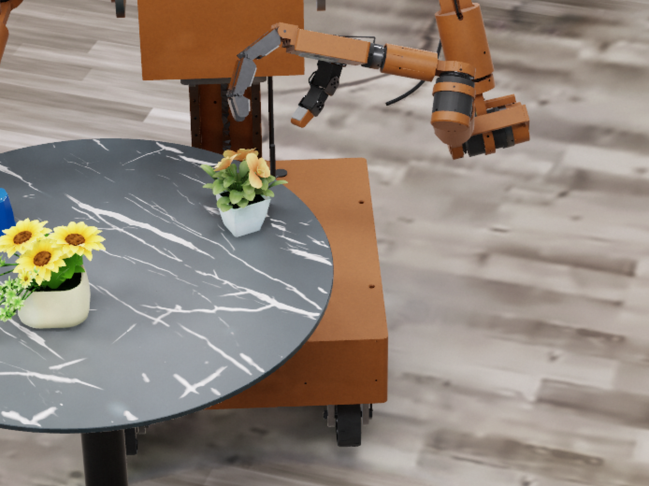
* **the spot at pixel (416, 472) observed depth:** 14.2 feet
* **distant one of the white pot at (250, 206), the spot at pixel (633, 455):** The spot at pixel (633, 455)
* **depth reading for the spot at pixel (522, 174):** 17.0 feet
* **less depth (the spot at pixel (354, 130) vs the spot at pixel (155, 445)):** The spot at pixel (155, 445)
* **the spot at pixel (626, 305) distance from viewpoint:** 15.6 feet
